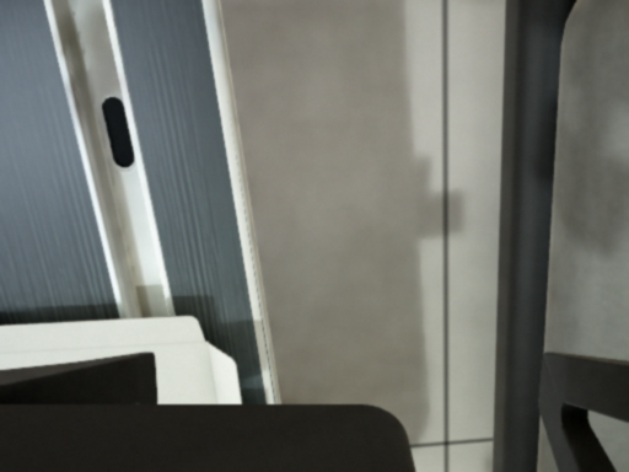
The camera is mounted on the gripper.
| pixel column 350, row 183 depth | 53.7 centimeters |
| excess range of pixel column 311, row 314 relative to pixel column 74, row 290 | 29.2 centimeters |
| depth at pixel column 353, row 133 | 52.3 centimeters |
| range to pixel column 60, row 239 | 27.7 centimeters |
| pixel column 412, row 207 distance from lens | 54.6 centimeters |
| camera range to pixel column 286, row 384 | 60.1 centimeters |
